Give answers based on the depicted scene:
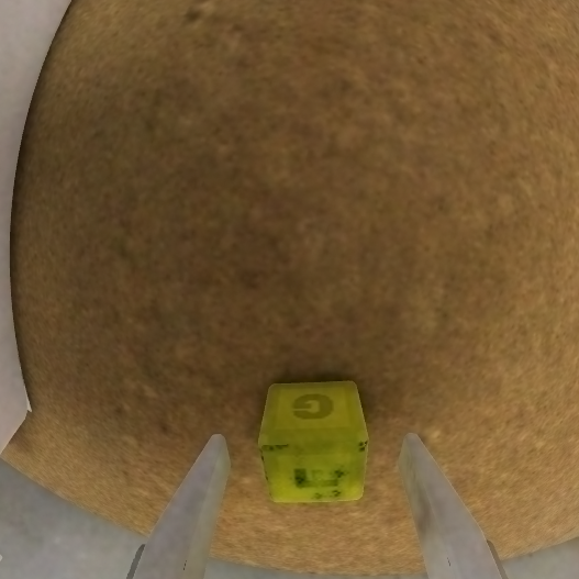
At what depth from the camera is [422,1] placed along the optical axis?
7.6cm

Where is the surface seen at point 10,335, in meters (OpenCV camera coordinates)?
(-0.159, 0.022, 0.122)

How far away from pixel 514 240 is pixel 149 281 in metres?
0.15

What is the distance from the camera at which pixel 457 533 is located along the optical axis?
0.05m

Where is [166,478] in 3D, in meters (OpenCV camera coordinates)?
(-0.076, 0.111, 0.149)

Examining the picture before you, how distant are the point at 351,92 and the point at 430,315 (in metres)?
0.09

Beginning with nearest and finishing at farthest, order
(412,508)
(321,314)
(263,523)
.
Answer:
(412,508)
(321,314)
(263,523)

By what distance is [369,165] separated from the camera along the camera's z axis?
98 mm

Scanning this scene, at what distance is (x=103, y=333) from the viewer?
124mm

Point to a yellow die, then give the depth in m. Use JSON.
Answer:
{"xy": [318, 415], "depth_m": 0.100}

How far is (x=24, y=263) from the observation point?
4.60 inches

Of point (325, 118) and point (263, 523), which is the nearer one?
point (325, 118)

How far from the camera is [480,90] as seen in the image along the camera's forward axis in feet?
0.28

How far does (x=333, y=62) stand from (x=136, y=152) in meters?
0.08

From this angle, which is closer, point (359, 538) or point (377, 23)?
point (377, 23)

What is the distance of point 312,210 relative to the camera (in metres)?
0.10

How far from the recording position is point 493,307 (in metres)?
0.11

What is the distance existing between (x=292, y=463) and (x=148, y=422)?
8.7 centimetres
